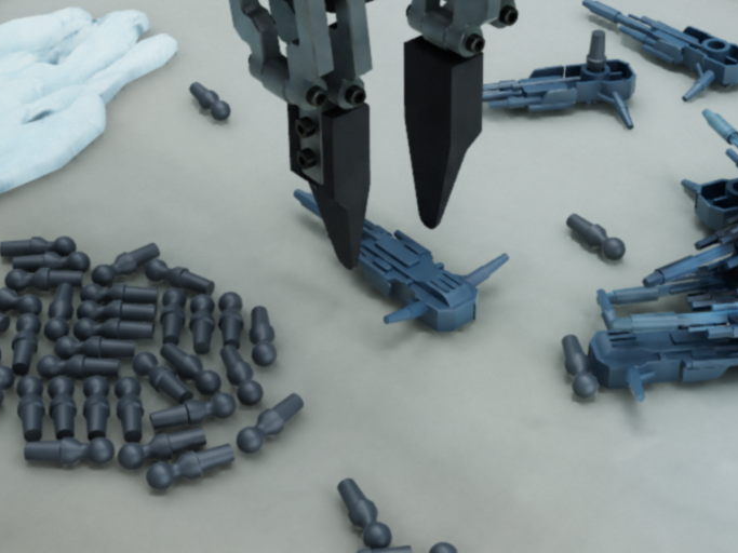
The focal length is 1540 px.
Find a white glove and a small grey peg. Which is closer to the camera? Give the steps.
White glove: at (1, 77), depth ≈ 55.2 cm
Small grey peg: at (160, 445), depth ≈ 39.6 cm
Depths: 39.6 < 55.2
Closer to the camera: small grey peg
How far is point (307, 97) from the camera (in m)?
0.391
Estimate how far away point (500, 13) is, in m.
0.426
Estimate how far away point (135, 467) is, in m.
0.394
